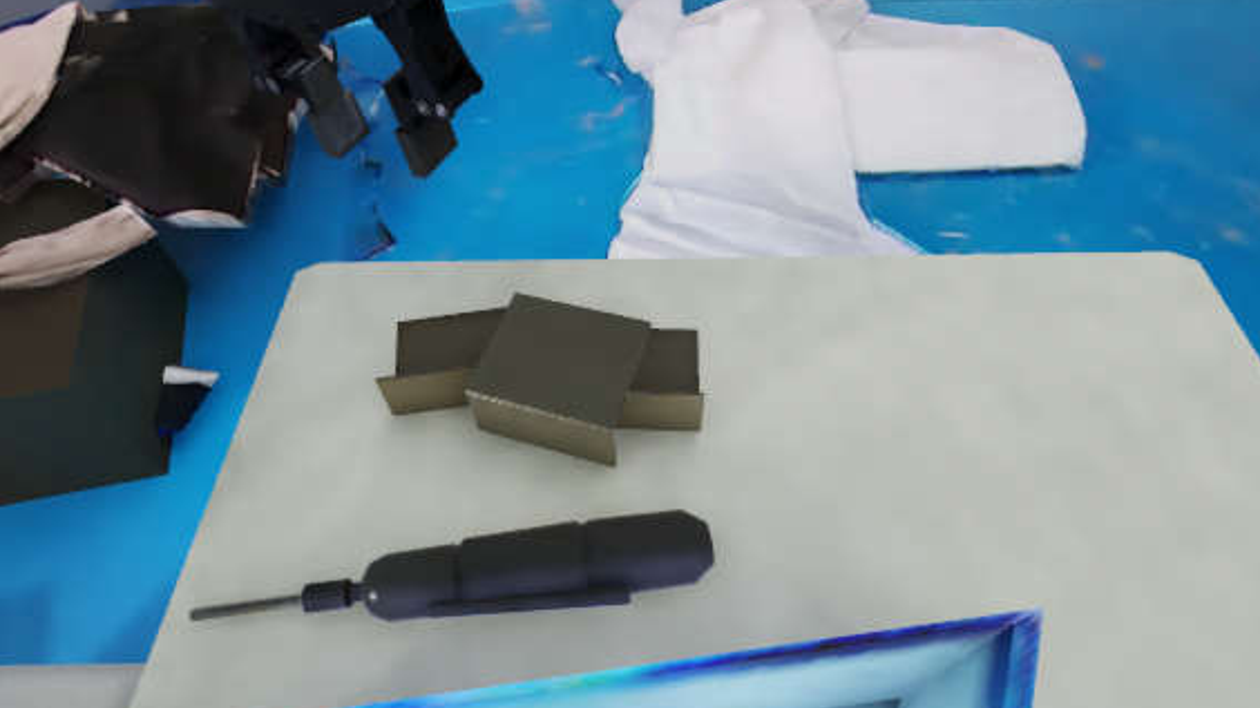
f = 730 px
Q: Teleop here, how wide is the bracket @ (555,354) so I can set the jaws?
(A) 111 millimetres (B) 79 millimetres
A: B
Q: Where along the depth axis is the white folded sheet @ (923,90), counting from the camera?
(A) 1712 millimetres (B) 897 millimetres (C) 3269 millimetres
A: A
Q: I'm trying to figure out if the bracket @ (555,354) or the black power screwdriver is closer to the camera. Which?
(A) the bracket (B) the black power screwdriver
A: B
